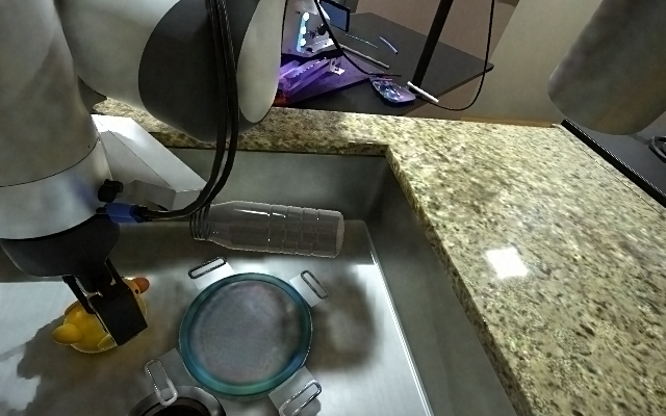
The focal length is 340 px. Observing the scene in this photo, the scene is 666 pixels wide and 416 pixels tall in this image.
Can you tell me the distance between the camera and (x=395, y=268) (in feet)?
1.50

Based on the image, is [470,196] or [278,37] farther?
[470,196]

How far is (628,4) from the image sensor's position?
0.186ft

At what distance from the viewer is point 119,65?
0.649 feet

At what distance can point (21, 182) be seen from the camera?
19.3 centimetres

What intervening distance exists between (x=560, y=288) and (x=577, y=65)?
34.0cm

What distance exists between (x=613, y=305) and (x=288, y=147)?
0.40m

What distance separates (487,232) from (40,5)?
0.40 m

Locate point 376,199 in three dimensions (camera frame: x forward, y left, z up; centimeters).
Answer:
(52.4, -6.7, 1.4)

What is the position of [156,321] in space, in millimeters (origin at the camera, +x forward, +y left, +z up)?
(394, 206, -133)

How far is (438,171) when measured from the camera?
45.0cm

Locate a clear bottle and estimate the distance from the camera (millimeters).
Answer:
(249,229), 447 millimeters

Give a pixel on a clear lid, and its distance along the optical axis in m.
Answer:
(222, 342), 0.376 m

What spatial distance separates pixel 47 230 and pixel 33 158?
0.05 metres

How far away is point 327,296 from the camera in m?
0.44

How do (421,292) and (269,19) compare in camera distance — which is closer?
(269,19)

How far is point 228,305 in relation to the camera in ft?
1.34

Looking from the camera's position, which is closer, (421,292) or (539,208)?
(421,292)

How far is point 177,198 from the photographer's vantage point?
27.1 centimetres
